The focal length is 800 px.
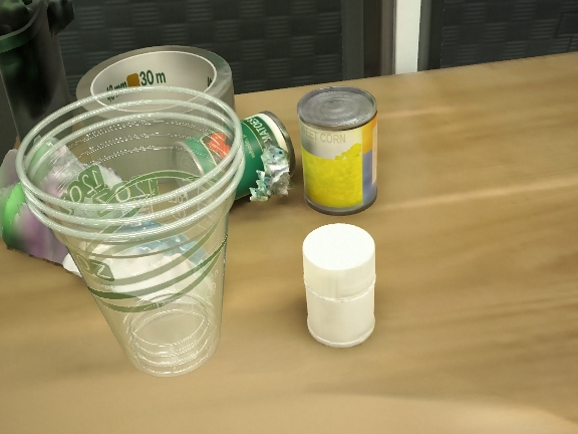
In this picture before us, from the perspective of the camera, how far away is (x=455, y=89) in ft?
1.973

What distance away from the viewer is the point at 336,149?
45.9 centimetres

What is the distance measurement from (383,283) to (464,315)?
0.047 m

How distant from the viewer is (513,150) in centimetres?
53.3

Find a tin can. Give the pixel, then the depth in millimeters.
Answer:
(347, 156), 462 millimeters

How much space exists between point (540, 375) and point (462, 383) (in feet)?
0.123

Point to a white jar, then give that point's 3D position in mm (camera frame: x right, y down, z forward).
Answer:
[344, 261], at (26, 21, 374)

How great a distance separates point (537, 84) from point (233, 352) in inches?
13.11

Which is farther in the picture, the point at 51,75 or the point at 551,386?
the point at 51,75

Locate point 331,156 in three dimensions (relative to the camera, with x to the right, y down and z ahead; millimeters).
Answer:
(25, -35, 462)

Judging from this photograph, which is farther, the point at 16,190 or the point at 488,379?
the point at 16,190

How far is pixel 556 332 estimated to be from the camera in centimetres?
40.3

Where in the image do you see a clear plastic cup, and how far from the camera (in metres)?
(90, 172), 0.376 metres

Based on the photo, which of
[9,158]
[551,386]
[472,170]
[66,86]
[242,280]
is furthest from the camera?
[66,86]

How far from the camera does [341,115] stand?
1.517 ft

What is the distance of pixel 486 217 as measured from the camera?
47.9 centimetres

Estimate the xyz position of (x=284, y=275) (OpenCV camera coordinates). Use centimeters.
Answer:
(-0.3, 3.3, 44.9)

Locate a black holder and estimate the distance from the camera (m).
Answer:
(20,55), 0.499 m

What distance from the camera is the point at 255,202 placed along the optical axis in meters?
0.505

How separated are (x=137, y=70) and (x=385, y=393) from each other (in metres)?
0.313

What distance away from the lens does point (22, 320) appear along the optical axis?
0.433 meters
